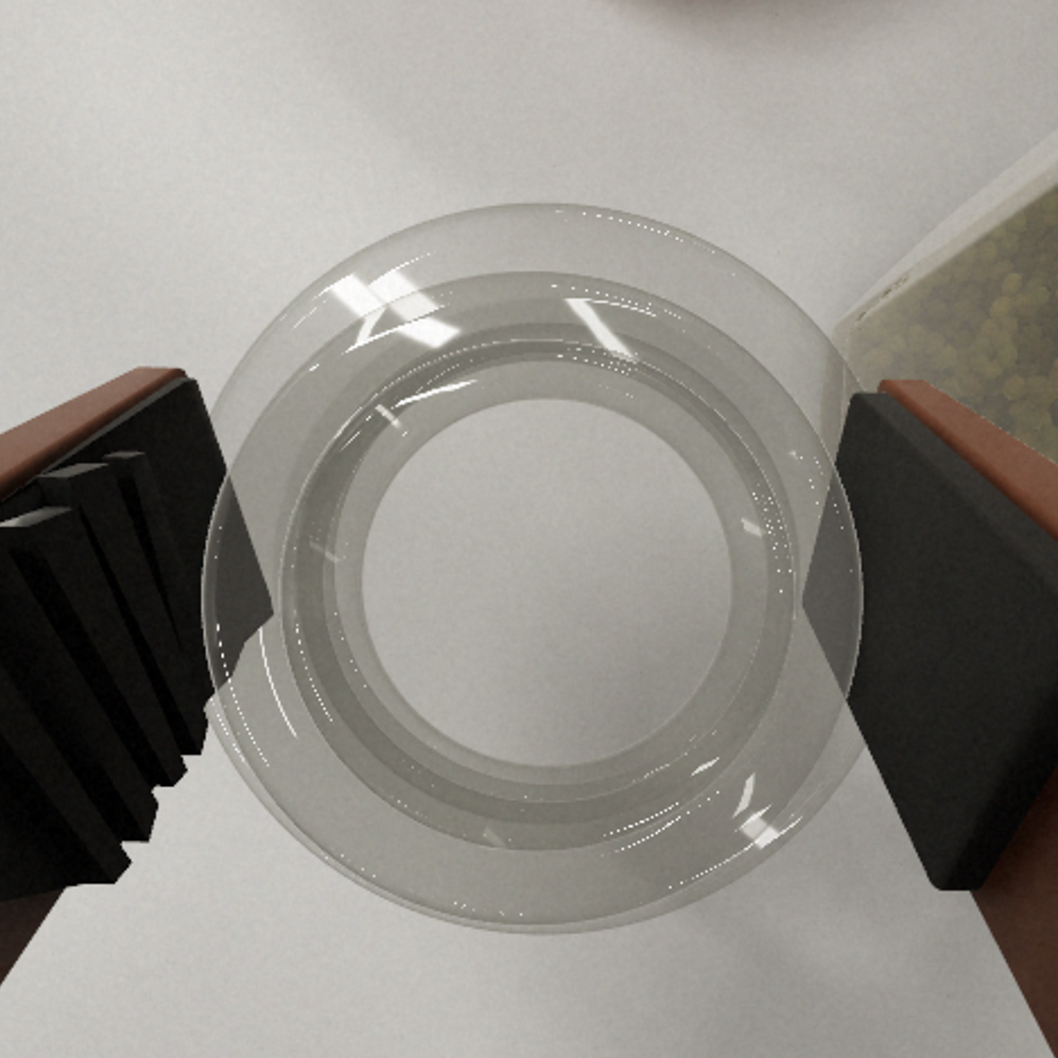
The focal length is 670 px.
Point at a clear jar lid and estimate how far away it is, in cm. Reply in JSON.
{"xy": [464, 670], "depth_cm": 5.8}
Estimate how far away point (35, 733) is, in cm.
4.1
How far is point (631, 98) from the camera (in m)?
0.20
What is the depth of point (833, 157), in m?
0.20
